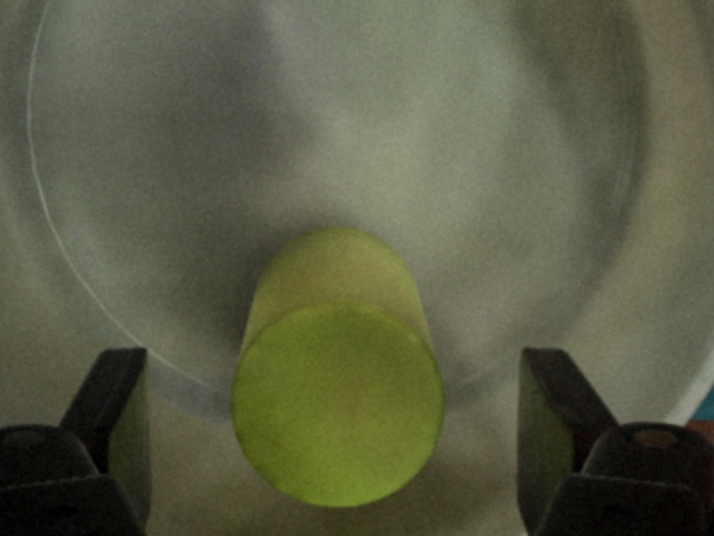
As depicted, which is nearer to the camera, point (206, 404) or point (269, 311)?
point (269, 311)

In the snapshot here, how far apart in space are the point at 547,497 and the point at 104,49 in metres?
0.121

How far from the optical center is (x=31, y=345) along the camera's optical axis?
21.7 cm

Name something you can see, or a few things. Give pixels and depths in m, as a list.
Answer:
- yellow-green cylinder (331, 423): 0.188 m

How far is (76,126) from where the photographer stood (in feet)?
0.777

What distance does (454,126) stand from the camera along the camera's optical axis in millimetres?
238

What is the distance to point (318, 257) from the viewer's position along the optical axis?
215mm

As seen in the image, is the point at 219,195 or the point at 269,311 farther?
the point at 219,195

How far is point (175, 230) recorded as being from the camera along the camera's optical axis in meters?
0.241

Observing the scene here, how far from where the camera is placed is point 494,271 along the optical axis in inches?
9.59

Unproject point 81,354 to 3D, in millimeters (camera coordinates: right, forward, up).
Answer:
(-47, 231, -15)

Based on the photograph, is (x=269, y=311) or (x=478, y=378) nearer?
(x=269, y=311)

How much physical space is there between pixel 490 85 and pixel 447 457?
0.065 metres

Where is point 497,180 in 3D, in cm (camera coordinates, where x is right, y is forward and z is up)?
(2.5, 24.0, 1.6)

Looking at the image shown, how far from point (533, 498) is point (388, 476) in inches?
1.14

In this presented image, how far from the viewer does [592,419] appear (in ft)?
0.482

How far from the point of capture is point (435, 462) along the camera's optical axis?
22.6 cm

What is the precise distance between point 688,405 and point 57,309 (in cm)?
10.9
